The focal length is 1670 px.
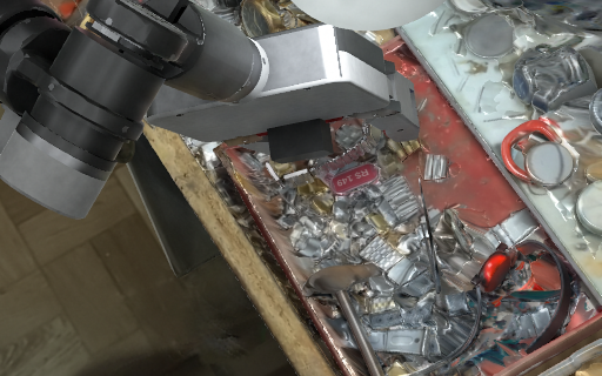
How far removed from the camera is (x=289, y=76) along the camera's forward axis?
1076mm

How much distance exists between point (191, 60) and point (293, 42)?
0.124 m

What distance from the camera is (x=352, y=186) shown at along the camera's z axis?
1.353m

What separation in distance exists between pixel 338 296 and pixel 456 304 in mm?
94

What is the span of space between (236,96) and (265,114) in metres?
0.076

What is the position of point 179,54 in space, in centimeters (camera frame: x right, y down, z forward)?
(-6.9, -7.5, 94.3)

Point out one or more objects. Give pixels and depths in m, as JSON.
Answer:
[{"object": "curved band", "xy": [483, 281], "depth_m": 1.274}, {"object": "small hammer", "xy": [327, 281], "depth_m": 1.300}, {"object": "light brown wooden board", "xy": [296, 335], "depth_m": 1.315}, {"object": "silver watch case", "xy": [553, 170], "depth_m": 1.249}]

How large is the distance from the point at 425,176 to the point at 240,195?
158 mm

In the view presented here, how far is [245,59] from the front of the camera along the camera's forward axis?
40.65 inches

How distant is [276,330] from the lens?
1.320 metres

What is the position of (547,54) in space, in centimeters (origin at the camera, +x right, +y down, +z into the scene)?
(19.0, -10.3, 128.6)

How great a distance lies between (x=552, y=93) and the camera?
4.149 ft

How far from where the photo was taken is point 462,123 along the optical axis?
4.460ft

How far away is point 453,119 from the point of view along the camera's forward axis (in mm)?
1363

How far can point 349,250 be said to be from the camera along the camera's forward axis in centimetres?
133.7

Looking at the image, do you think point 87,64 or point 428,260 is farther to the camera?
point 428,260

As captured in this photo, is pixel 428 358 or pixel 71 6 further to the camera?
pixel 71 6
